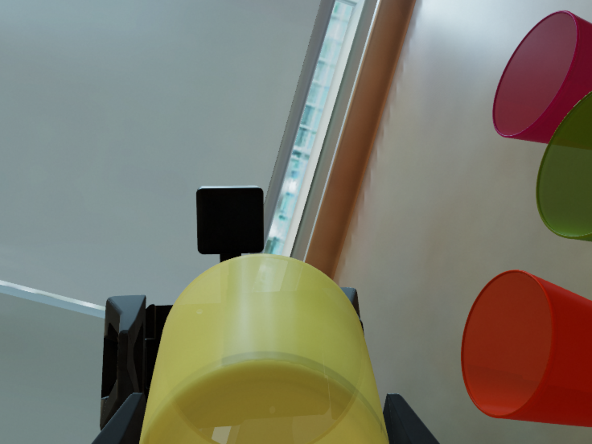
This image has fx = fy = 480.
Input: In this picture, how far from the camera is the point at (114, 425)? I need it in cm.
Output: 10.3
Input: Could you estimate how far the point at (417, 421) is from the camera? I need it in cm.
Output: 10.9
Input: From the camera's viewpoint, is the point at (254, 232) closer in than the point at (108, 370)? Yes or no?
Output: no
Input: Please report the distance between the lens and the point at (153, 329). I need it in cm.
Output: 26.6
